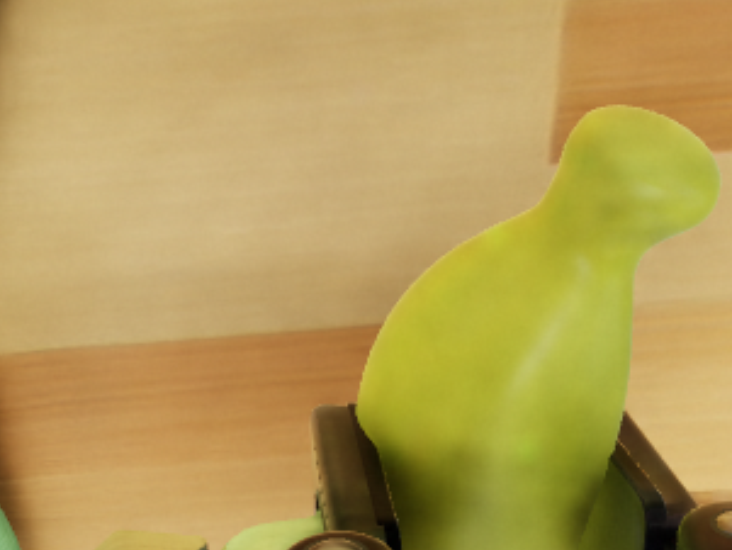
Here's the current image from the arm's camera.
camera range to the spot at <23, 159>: 21.1 centimeters
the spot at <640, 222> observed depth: 13.5 centimeters
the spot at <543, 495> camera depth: 14.5 centimeters
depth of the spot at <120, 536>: 12.2 centimeters
